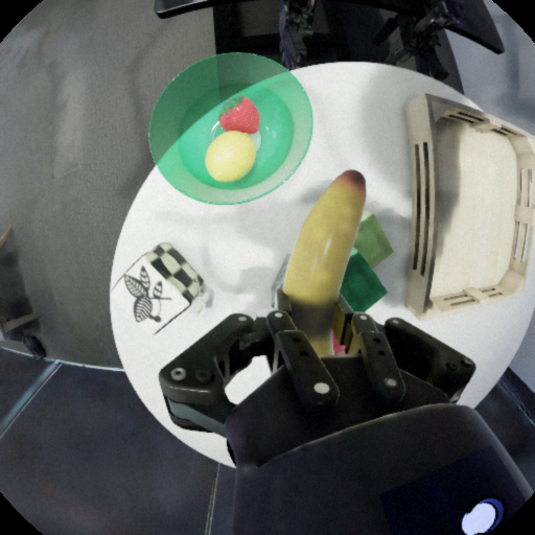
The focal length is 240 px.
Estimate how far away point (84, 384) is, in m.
1.166
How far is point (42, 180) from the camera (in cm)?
92.2
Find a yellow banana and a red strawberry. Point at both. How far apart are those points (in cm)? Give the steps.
Yellow banana: at (328, 215), depth ≈ 13.4 cm
Red strawberry: at (245, 110), depth ≈ 21.5 cm
Gap in the image plane ≈ 14.8 cm
Depth gap = 21.5 − 13.4 = 8.1 cm
Total distance = √(gap in the image plane² + depth gap²) = √(14.8² + 8.1²) = 16.9 cm
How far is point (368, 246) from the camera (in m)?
0.251
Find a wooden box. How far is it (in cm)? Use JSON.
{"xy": [473, 259], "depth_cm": 30.3}
